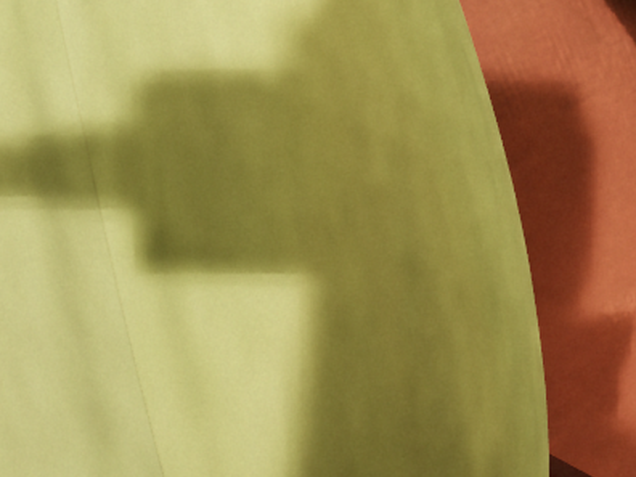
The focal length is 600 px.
What's the camera depth reading for the surface at column 630, row 132? Roughly is fine. Spell it out. -> fifteen centimetres
i need the depth for the surface at column 561, row 193
Roughly is fine. Spell it out. -> fifteen centimetres
How long would a straight line from the surface at column 633, row 113 to the surface at column 548, row 95 be? Roughly is fine. Spell it out. -> three centimetres
What distance is the surface at column 633, row 113 from the camera at? Roughly is fine. Spell it out. -> fifteen centimetres
Tell me the distance from the viewpoint to the surface at column 548, row 95. Roughly is fine. Spell it out. -> fourteen centimetres
How far apart, point to point, are the surface at column 561, row 193 and the surface at column 529, row 18? Roughly is fine. Spell it out. -> five centimetres
